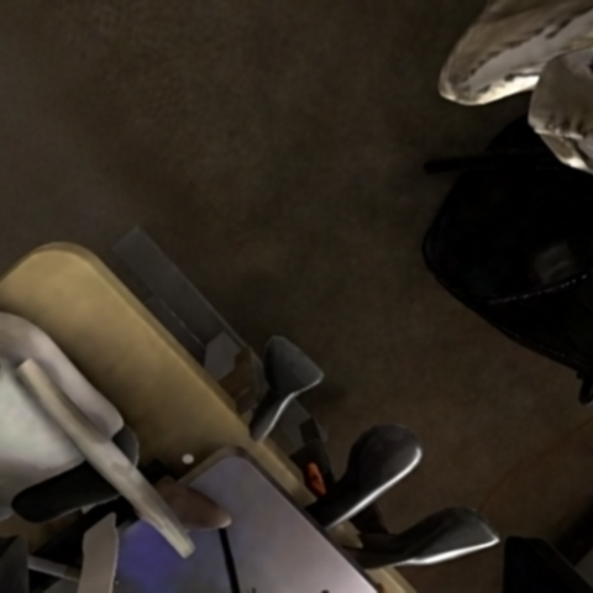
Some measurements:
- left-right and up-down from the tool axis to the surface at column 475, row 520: Right: 174 millimeters / down: 149 millimeters
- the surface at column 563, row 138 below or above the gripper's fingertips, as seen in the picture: Above
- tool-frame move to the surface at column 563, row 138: Right: 244 millimeters / up: 149 millimeters / forward: 286 millimeters
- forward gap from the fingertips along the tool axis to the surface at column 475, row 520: 255 millimeters
